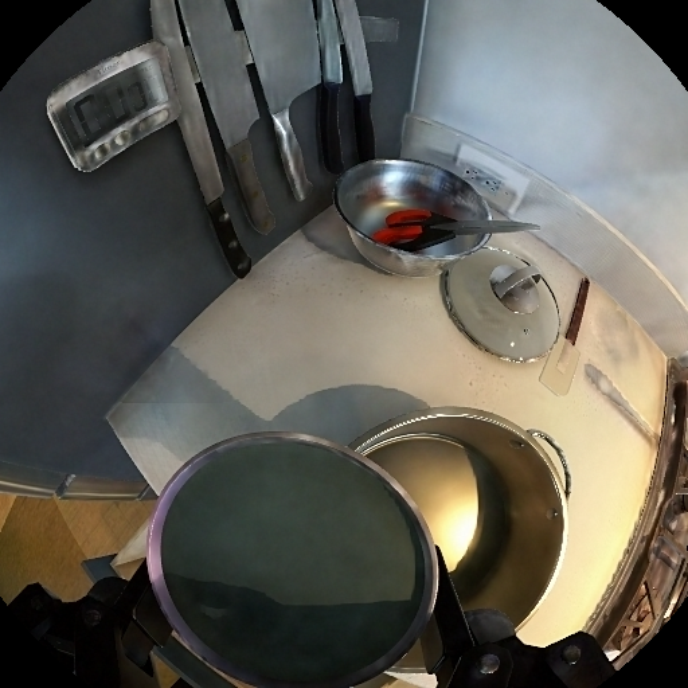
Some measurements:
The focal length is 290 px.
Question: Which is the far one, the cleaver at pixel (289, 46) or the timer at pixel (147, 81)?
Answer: The more distant is the cleaver.

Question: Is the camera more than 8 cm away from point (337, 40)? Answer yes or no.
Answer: yes

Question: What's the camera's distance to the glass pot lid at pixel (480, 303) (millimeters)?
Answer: Roughly 316 mm.

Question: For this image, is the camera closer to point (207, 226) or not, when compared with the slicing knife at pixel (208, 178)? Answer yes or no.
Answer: no

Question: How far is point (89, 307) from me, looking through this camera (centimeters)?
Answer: About 19.2 cm from the camera.

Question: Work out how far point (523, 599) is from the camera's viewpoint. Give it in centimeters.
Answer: Its depth is about 14.4 cm.

